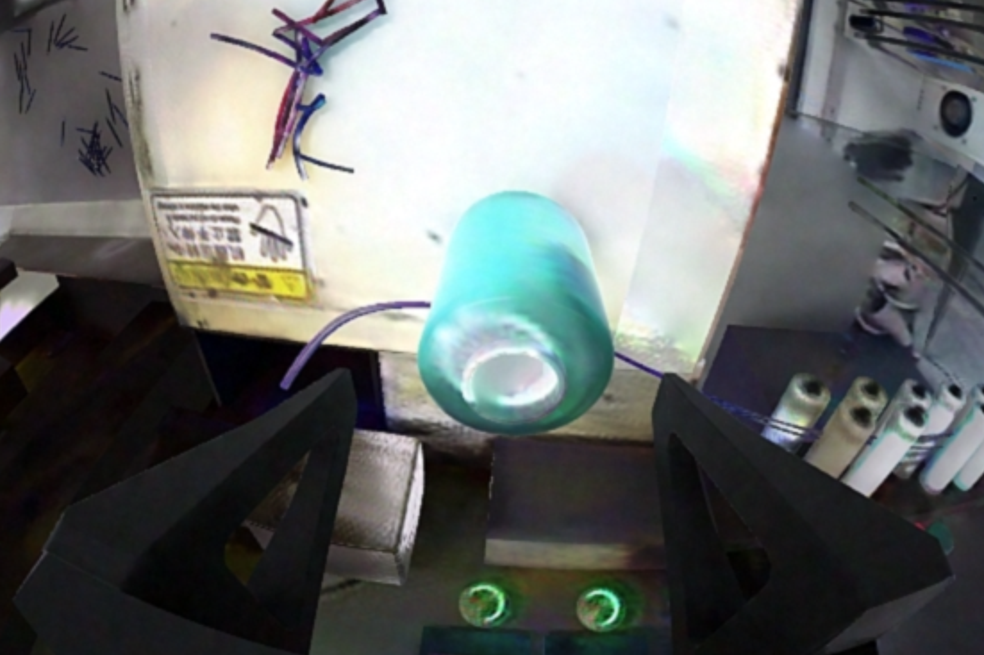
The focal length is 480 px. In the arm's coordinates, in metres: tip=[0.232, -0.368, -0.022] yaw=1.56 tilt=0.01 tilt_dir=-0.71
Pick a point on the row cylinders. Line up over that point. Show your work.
Row cylinders: pixel (847, 431)
Going straight down, the gripper lands at: (513, 251)
Error right in the picture ≈ 0.149 m
Error up in the picture ≈ -0.052 m
Picture right, in the arm's axes = (cos(yaw), sin(yaw)) = (cos(1.56), sin(1.56)) = (0.011, 1.000)
Picture up, in the arm's axes = (-sin(yaw), cos(yaw)) = (-1.000, 0.011)
Move = error right × picture right + error up × picture up = 0.149 × (0.011, 1.000) + (-0.052) × (-1.000, 0.011) = (0.054, 0.148) m
Goal = tip + move = (0.232, -0.368) + (0.054, 0.148) = (0.286, -0.220) m
Distance to move = √(0.054² + 0.148²) = 0.158 m
Lined up before moving (within 0.02 m)? 0.158 ≥ 0.02, so no
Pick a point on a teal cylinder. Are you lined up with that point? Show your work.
Teal cylinder: pixel (495, 347)
Going straight down, the gripper lands at: (513, 251)
Error right in the picture ≈ -0.002 m
Error up in the picture ≈ 0.009 m, after correcting for the viewing angle (in raw pixels, the point is below the landing spot)
Picture right, in the arm's axes = (cos(yaw), sin(yaw)) = (cos(1.56), sin(1.56)) = (0.011, 1.000)
Picture up, in the arm's axes = (-sin(yaw), cos(yaw)) = (-1.000, 0.011)
Move = error right × picture right + error up × picture up = -0.002 × (0.011, 1.000) + 0.009 × (-1.000, 0.011) = (-0.009, -0.002) m
Goal = tip + move = (0.232, -0.368) + (-0.009, -0.002) = (0.223, -0.370) m
Distance to move = √((-0.009)² + (-0.002)²) = 0.009 m
Lined up (within 0.02 m)? 0.009 < 0.02, so yes
